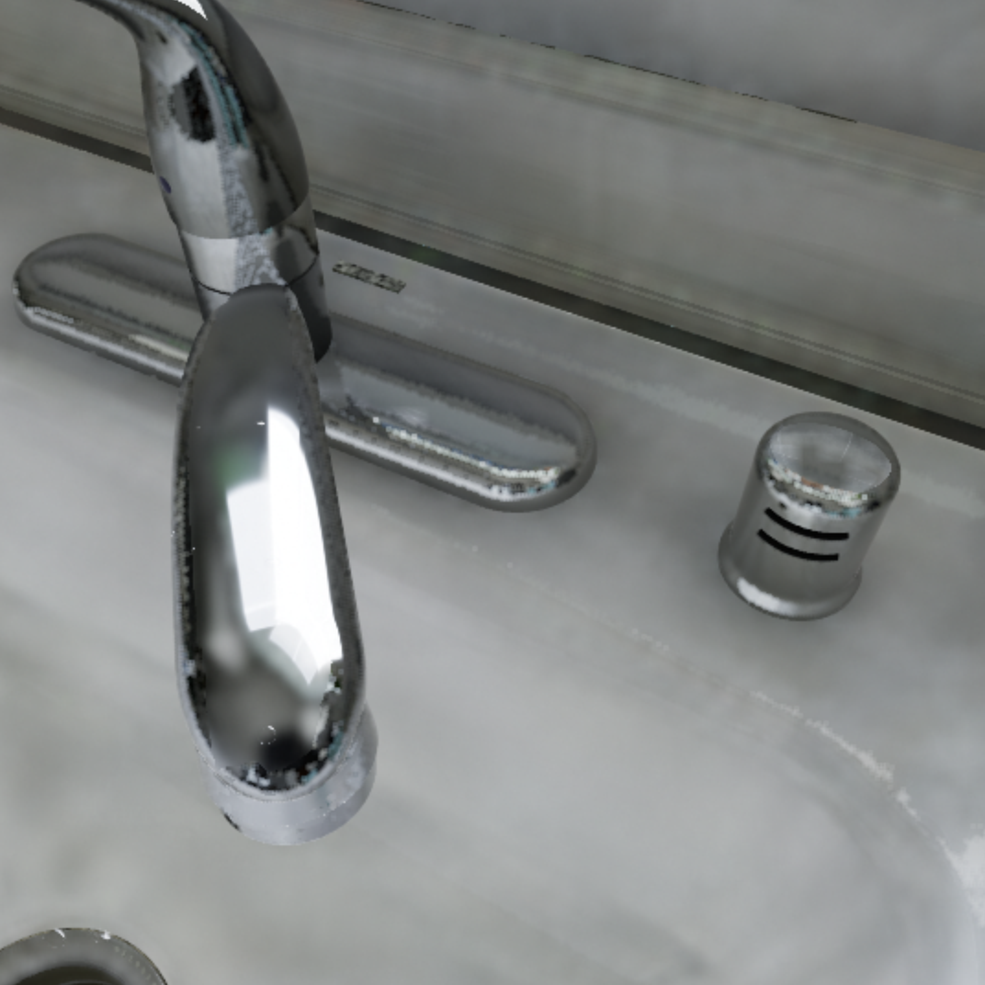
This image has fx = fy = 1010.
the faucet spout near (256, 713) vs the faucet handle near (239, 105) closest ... faucet spout
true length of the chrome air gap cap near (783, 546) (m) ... 0.07
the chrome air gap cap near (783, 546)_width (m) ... 0.04
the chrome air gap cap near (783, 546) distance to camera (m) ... 0.30
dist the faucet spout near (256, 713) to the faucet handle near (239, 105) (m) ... 0.22
